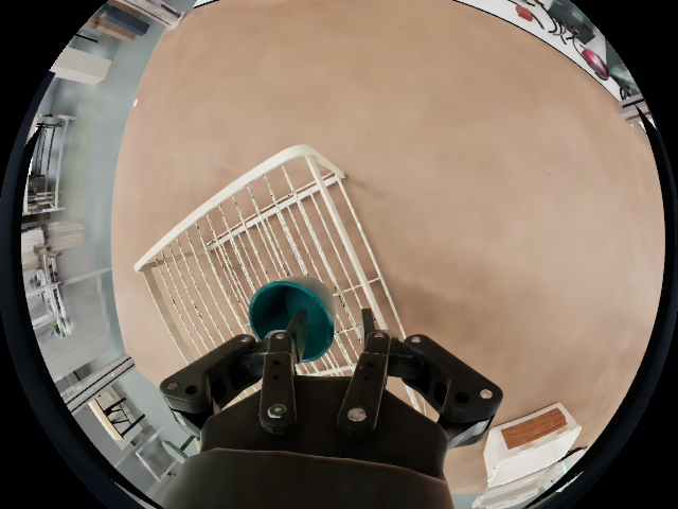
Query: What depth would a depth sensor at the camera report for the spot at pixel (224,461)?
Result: 2.8 centimetres.
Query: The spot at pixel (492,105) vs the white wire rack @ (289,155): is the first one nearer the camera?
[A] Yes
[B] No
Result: [B]
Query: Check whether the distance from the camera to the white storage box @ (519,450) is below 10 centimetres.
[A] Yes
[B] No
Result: [B]
